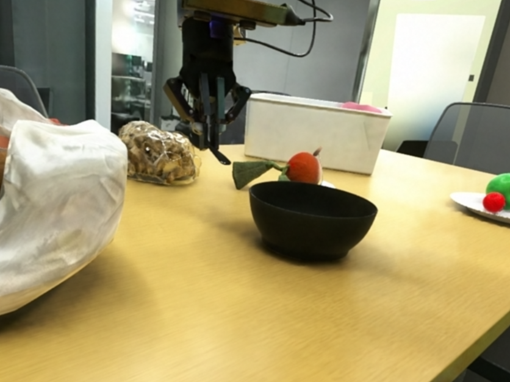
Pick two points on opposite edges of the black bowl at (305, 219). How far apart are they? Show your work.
Physical size ≈ 14.8 cm
Edge pixels: (251, 212), (368, 231)
Size in the image = √((368 - 251)² + (231 - 212)²) = 119 px
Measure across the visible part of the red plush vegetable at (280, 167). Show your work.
Physical size ≈ 17.4 cm
Edge pixels: (232, 169), (322, 167)
Size in the image = √((322 - 232)² + (169 - 167)²) = 90 px
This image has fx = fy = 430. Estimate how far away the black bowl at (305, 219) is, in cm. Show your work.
Depth = focal length · physical size / size in the image = 430 · 14.8 / 119 = 53.5 cm
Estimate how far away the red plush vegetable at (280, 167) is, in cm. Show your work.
Depth = focal length · physical size / size in the image = 430 · 17.4 / 90 = 83.1 cm
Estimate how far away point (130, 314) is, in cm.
38.5
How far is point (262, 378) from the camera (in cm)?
32.5
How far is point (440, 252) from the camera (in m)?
0.64
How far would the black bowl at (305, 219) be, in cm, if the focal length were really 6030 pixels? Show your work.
Depth = focal length · physical size / size in the image = 6030 · 14.8 / 119 = 749.9 cm
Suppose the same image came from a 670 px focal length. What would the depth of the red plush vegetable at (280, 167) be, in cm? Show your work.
Depth = focal length · physical size / size in the image = 670 · 17.4 / 90 = 129.5 cm
